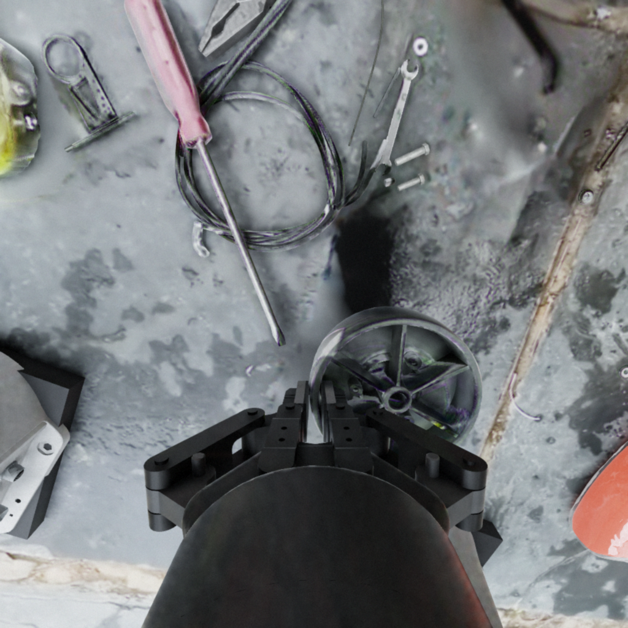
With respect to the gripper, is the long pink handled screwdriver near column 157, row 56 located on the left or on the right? Left.
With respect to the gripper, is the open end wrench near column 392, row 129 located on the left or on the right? Right.
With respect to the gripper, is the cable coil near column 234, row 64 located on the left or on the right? Left.
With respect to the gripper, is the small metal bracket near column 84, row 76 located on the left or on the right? Left.
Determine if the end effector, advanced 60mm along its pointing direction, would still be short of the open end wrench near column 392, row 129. Yes.
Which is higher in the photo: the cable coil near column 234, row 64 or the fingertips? The cable coil near column 234, row 64.
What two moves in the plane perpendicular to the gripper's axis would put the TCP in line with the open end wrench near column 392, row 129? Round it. 0.07m right; 0.19m up.
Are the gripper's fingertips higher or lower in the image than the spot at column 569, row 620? Higher.
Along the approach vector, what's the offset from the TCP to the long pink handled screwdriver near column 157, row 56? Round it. Approximately 0.07m.
